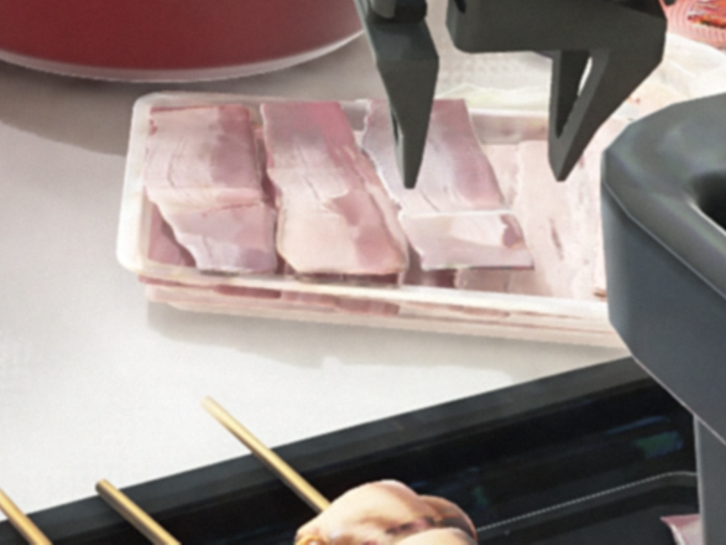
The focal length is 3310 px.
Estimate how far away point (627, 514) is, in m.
1.033
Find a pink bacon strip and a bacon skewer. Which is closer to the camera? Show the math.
Pink bacon strip: pixel (312, 185), depth ≈ 119.9 cm
Bacon skewer: pixel (368, 517), depth ≈ 95.6 cm
Comparison: 95.6 < 119.9
Answer: bacon skewer
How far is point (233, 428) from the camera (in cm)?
102.8
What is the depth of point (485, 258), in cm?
114.3
